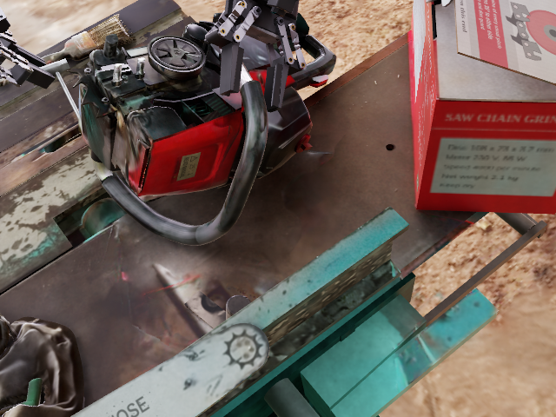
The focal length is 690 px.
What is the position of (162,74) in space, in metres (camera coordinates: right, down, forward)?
(-0.144, -0.166, 0.854)

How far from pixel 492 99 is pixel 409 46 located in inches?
15.54

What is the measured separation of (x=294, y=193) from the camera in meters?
0.979

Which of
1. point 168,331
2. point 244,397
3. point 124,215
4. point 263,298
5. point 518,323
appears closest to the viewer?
point 263,298

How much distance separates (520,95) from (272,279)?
1.249 feet

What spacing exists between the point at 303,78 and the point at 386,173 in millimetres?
186

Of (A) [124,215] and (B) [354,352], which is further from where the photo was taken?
(A) [124,215]

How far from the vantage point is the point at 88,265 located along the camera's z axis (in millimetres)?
936

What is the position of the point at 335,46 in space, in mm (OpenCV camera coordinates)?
(204, -572, 2431)

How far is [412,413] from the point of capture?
171.4 centimetres

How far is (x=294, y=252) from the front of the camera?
0.926 metres

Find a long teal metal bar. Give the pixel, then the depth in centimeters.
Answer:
(351, 286), 87.2 centimeters

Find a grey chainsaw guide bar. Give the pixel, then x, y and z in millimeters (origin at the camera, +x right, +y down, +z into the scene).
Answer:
(193, 389), at (-85, 182, 693)

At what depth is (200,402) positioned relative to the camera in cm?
68.5

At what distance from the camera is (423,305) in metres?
1.876

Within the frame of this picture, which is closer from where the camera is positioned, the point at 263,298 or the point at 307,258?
the point at 263,298

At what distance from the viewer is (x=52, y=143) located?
105.8cm

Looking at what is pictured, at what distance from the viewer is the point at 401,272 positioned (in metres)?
0.898

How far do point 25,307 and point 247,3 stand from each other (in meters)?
0.485
